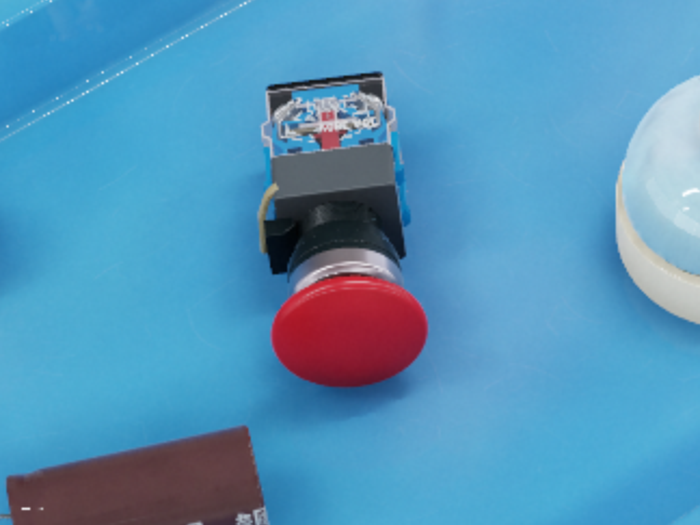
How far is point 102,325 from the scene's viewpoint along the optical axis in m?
1.13

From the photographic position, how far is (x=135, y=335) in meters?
1.13

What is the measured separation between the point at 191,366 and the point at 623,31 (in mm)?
154

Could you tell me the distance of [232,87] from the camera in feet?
3.87

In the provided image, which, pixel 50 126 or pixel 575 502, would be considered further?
pixel 50 126

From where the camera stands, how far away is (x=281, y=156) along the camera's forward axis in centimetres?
112.1

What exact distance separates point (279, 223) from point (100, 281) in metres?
0.06

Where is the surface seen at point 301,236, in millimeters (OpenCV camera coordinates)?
(-12, -7, 1116)

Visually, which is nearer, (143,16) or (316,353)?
(316,353)

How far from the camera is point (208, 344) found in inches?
44.33

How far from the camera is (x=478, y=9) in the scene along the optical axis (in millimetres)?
1186

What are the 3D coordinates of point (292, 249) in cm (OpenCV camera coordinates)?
(-1.5, -0.3, 112.0)

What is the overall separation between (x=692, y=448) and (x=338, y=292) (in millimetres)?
96

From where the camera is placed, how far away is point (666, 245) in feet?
3.61

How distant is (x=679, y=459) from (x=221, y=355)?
12.2cm

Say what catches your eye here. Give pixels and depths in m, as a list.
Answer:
- brown electrolytic capacitor (85, 519): 1.063 m
- red push button (305, 139): 1.124 m

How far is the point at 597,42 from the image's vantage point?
1175 mm
